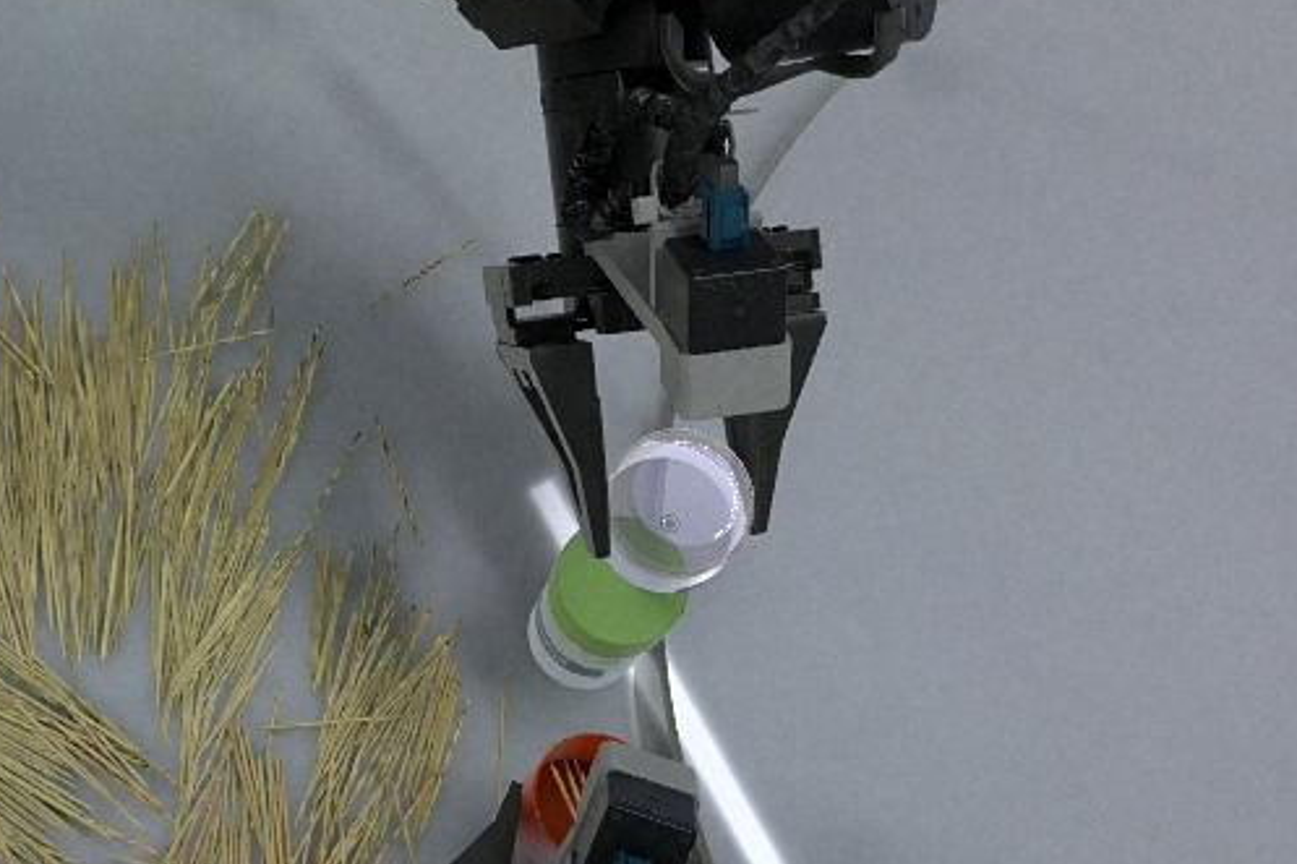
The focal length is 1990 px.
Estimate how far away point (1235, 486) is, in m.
0.842
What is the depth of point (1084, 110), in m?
0.890
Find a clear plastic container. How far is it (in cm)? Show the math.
Position in the image: (687, 515)
Edge pixels: (678, 591), (683, 428)
Size in the image = √((683 − 678)² + (591 − 428)²) = 163 px
Physical size ≈ 5.6 cm
Distance = focal length × physical size / size in the image = 1990 × 5.6 / 163 = 68.4 cm
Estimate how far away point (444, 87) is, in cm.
87.4
